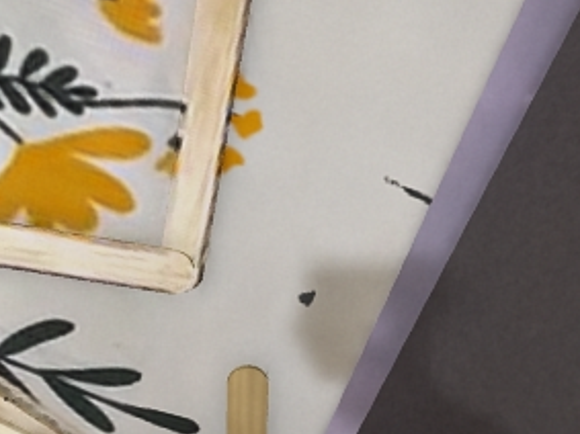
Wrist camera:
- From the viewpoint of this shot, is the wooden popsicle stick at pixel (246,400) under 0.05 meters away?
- no
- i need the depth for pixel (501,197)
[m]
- Somewhere near 0.27 meters.
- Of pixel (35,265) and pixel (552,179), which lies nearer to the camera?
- Pixel (35,265) is nearer.
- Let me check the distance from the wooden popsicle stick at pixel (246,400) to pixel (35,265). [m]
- ~0.07 meters
